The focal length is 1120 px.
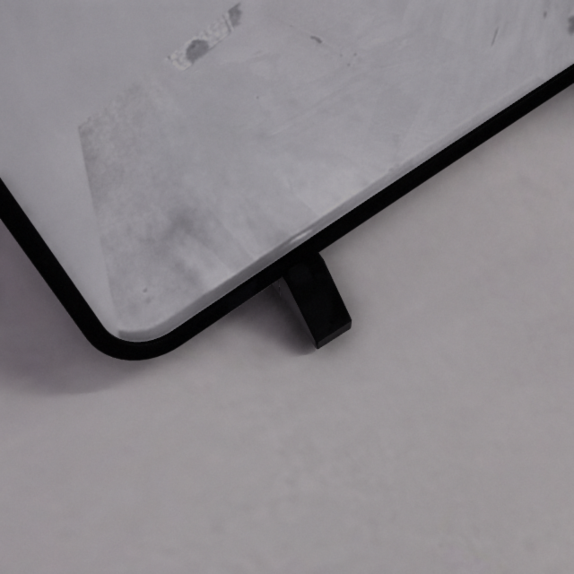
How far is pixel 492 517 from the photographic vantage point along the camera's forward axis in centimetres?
34.7

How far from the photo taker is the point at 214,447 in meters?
0.356

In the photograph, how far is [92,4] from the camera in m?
0.280

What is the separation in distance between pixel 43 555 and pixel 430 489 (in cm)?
12.2

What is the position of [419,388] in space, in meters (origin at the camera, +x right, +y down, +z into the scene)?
(0.043, 0.033, 0.362)

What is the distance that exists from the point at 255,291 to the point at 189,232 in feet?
0.105

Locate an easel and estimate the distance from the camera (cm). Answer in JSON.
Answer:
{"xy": [320, 324], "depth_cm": 35.5}

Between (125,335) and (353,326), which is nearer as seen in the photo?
(125,335)

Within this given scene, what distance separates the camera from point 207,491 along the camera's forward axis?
351 millimetres

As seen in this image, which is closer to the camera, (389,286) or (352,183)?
(352,183)

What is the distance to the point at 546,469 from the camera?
0.352 meters

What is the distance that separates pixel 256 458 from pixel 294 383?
28 millimetres

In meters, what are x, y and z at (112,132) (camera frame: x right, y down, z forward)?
(-0.047, -0.041, 0.299)

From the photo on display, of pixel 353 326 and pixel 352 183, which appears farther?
pixel 353 326

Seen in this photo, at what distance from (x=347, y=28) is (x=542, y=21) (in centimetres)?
6.9

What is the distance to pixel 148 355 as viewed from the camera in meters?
0.339

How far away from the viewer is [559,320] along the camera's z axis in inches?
14.52

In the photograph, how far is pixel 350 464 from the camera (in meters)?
0.353
